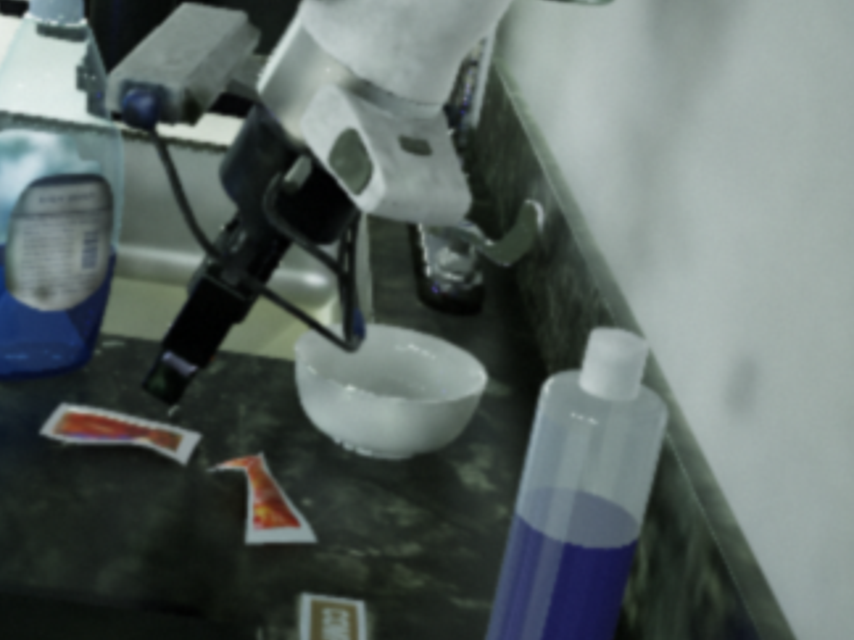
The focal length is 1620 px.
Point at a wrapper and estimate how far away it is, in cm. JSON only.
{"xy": [177, 449], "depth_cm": 92.8}
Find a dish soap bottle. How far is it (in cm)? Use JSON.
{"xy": [38, 296], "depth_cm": 96.8}
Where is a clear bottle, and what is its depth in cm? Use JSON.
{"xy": [602, 509], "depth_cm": 69.9}
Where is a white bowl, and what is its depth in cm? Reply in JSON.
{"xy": [391, 414], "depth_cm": 93.2}
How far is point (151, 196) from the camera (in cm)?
159.9
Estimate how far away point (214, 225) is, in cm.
161.1
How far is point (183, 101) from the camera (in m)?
0.77
